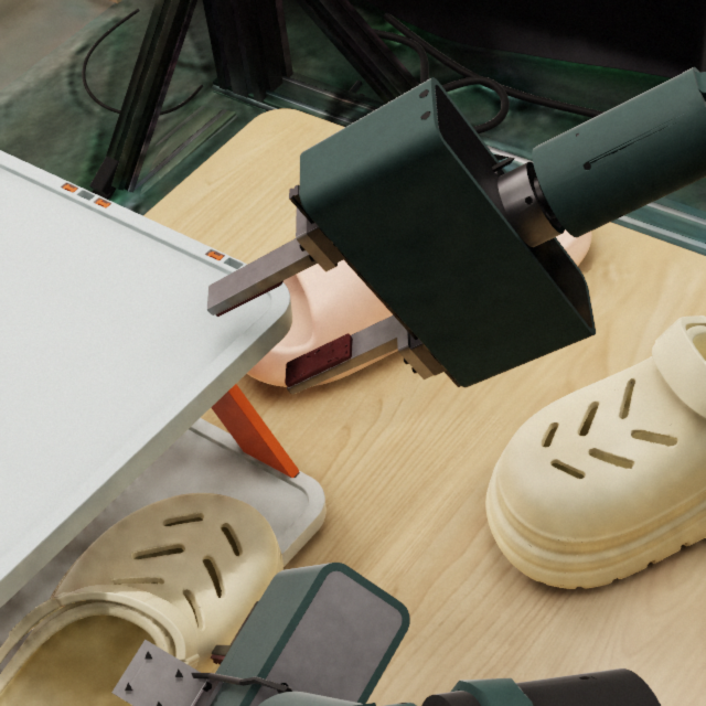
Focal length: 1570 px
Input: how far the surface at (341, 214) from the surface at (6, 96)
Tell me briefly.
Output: Looks like 177.6 cm.
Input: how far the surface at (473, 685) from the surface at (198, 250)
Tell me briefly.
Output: Looks like 38.3 cm.
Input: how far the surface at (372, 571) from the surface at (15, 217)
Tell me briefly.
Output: Looks like 28.3 cm.
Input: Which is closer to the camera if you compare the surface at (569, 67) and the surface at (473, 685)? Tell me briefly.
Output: The surface at (473, 685).
